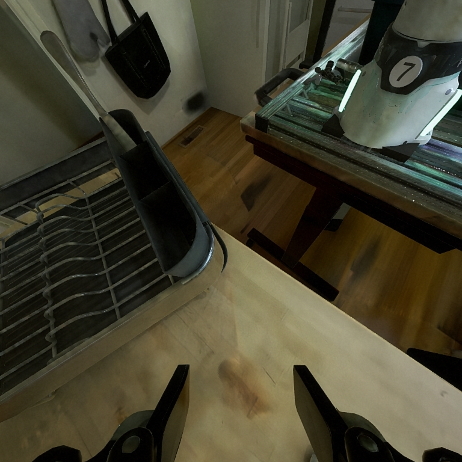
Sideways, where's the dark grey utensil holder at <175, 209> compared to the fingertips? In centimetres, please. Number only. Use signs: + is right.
-8.6
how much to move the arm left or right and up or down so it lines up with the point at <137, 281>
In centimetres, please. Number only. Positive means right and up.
[-15.2, 2.6]
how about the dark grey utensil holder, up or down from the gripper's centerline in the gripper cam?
up
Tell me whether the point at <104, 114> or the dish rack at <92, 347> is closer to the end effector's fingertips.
dish rack at <92, 347>
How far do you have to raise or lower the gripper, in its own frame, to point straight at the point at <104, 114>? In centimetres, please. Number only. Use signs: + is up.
29.1
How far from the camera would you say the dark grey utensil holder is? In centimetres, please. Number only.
24.8
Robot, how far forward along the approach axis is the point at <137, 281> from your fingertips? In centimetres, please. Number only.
16.9
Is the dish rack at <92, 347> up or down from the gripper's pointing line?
down
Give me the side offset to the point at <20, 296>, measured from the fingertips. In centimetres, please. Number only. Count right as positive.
-36.4
